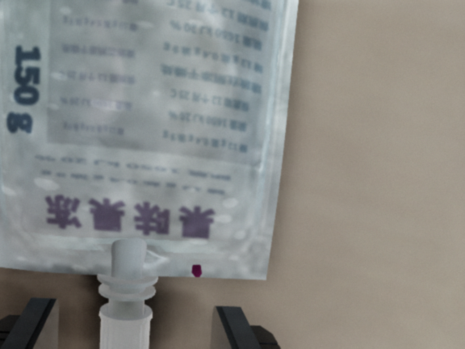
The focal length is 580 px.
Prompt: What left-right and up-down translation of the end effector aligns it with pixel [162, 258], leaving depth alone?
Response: Right 0.8 centimeters, then up 1.9 centimeters

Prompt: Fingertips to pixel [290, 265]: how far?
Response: Roughly 5.2 centimeters

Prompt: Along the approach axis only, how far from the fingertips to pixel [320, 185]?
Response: Roughly 2.1 centimeters

